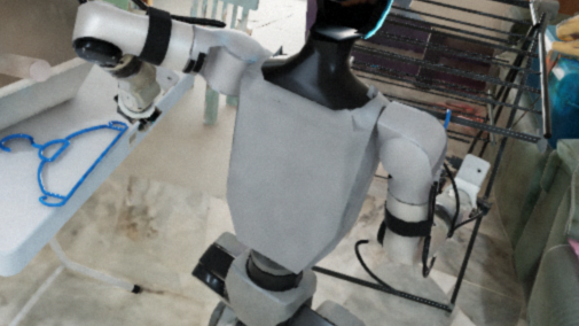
Would you say the blue hanger located at (38, 146) or the black drying rack located at (539, 14) is farther from the camera?
A. the black drying rack B. the blue hanger
=> A. the black drying rack
Would you say point (53, 265) or point (132, 173) is farther from the camera?
A. point (132, 173) B. point (53, 265)
=> A. point (132, 173)
Would you say point (341, 259) or point (466, 199) is farther from the camera?
A. point (341, 259) B. point (466, 199)
=> A. point (341, 259)
Would you say point (23, 187) or point (490, 129) is farther from the camera?
A. point (490, 129) B. point (23, 187)
=> A. point (490, 129)
